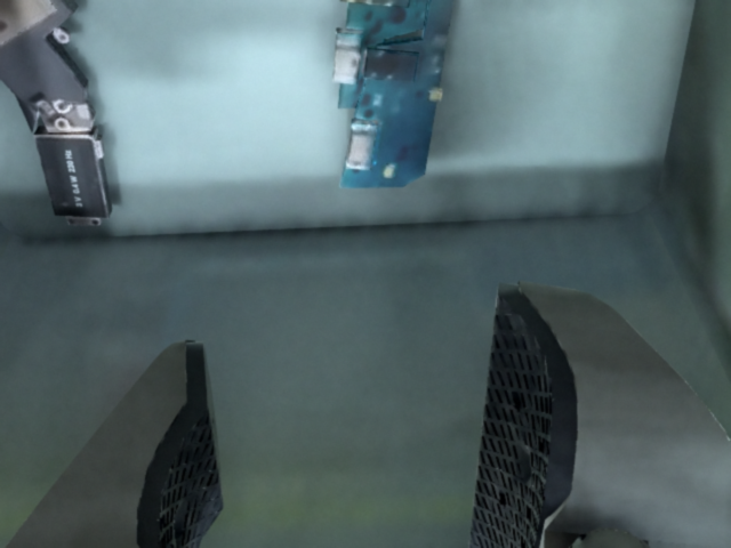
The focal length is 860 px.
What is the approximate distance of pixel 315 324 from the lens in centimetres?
18.1

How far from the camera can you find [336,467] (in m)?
0.154

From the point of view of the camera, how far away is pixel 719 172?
164 mm

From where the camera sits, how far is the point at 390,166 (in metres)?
0.188

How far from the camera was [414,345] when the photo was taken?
6.88 inches

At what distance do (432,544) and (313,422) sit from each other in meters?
0.033

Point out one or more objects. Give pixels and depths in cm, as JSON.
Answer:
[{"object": "blue circuit board", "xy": [388, 150], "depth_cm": 18.6}]

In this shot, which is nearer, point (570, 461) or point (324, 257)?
point (570, 461)

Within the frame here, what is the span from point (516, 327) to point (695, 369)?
8.6 centimetres

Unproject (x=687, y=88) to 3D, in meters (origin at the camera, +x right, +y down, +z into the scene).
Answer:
(0.066, -0.038, 0.176)

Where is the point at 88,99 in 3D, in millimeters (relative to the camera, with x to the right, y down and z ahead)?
(-57, -36, 179)

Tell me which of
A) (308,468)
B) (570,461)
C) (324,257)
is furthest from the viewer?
(324,257)

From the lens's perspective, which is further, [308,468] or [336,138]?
[336,138]

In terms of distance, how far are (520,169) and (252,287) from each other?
6.5 centimetres

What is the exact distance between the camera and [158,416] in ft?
0.352

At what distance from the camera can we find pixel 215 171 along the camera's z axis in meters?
0.194

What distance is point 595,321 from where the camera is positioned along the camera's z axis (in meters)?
0.093

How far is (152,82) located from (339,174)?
0.147 feet
